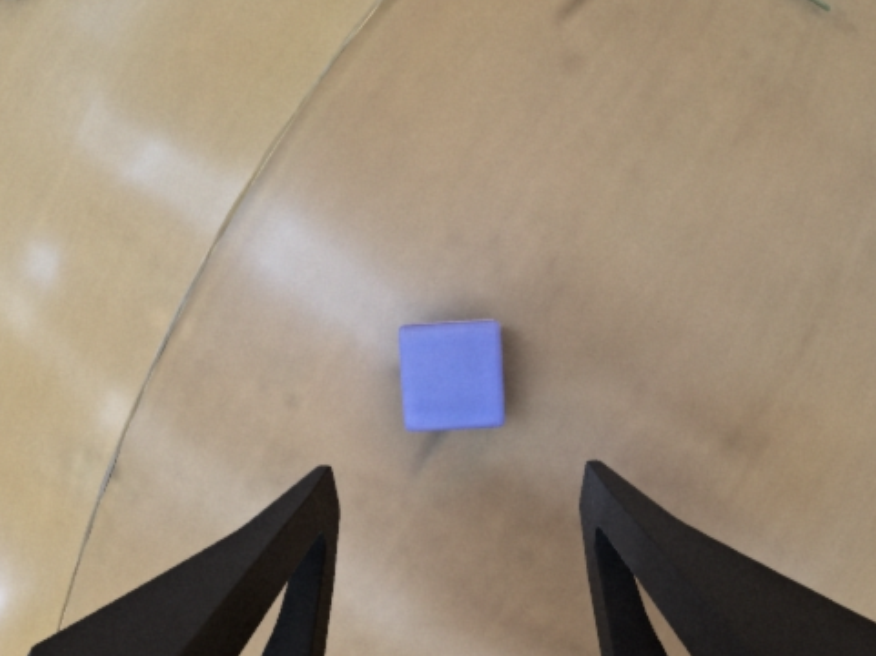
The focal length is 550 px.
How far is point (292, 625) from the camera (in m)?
0.09
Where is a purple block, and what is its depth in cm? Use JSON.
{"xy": [461, 381], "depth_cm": 15.1}
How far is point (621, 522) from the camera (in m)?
0.09
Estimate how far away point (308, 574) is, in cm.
9.9
